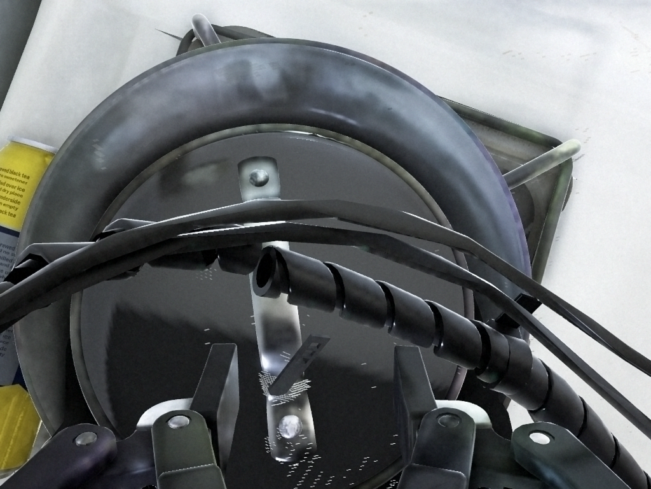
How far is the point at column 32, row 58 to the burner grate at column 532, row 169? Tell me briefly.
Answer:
Approximately 254 mm.
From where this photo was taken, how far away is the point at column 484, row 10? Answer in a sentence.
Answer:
It's 355 mm away.
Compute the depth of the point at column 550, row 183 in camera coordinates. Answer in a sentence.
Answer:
It's about 362 mm away.
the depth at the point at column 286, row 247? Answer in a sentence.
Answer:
I'd estimate 240 mm.
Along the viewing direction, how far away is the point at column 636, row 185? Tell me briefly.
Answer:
Around 364 mm.
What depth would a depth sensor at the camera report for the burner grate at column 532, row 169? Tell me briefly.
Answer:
Depth: 323 mm.
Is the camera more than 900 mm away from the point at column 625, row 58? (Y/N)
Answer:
N
